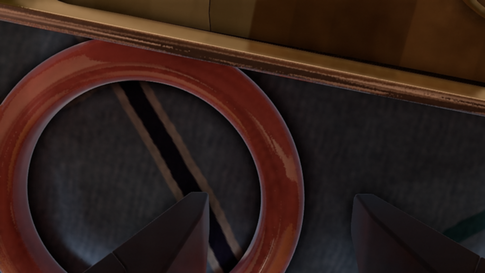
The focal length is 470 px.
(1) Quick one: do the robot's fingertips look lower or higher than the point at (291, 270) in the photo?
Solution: higher
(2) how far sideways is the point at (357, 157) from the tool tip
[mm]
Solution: 20 mm right
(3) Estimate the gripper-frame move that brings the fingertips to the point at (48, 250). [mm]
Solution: 61 mm left; 17 mm down; 8 mm forward
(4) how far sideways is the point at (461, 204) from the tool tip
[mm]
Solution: 48 mm right
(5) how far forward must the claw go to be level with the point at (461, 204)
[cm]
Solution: about 1 cm
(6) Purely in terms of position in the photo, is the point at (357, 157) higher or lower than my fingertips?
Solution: higher
